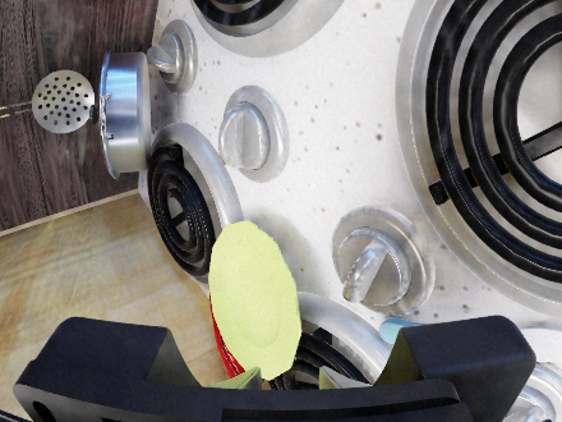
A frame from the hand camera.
Would moving the gripper 34 cm in its pointing direction leave it still before the silver slotted ladle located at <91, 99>? Answer: no
how far is the green plate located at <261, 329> away from the gripper tips
[centimetres] Answer: 7 cm
offset fingertips→the silver metal pot located at <132, 73>, gripper frame, all three axes
[centimetres] Answer: 10 cm to the left, then 12 cm up, then 12 cm forward
So is the silver slotted ladle left of the fingers, or right of them? Answer: left
What forward advance puts the fingertips level with point <281, 173>? [centimetres] Answer: 8 cm
Which direction, up or down in its own view, must the hand go to point right at the silver slotted ladle? Answer: up
I need to point straight at point <392, 333>. How much left/right, how much up/down? [centimetres] Answer: 5 cm to the right, then 1 cm up
